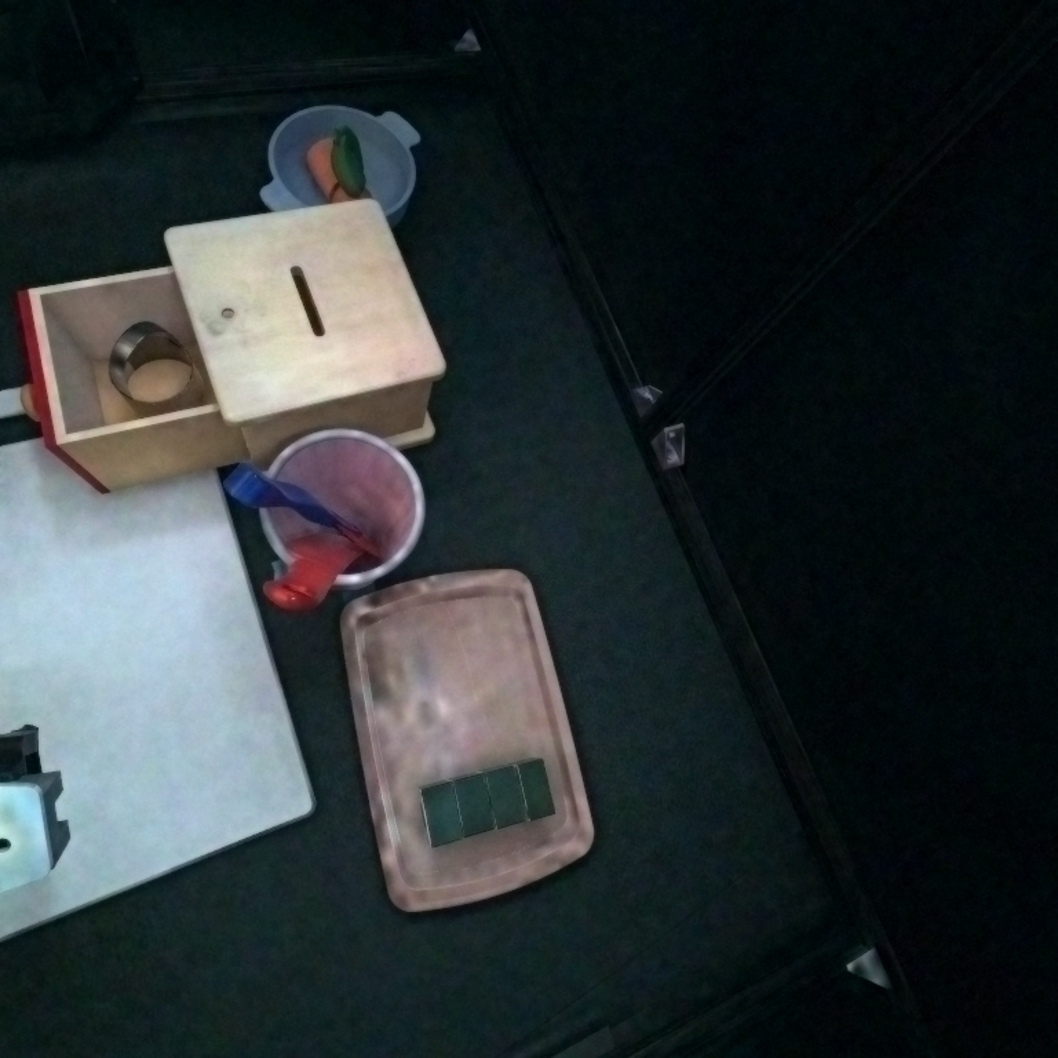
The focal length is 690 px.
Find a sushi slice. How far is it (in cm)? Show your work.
Location: (498, 790)
Endpoints: (495, 766), (512, 825)
Apparent span = sqrt((512 - 495)^2 + (825 - 766)^2) = 61 px
Physical span: about 4.0 cm
Distance from the camera = focal length * physical span / apparent span = 690 * 4.0 / 61 = 45.2 cm
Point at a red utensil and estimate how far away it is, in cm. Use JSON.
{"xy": [298, 590], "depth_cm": 36.1}
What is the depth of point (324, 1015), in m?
0.447
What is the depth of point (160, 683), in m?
0.477
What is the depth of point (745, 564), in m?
0.574
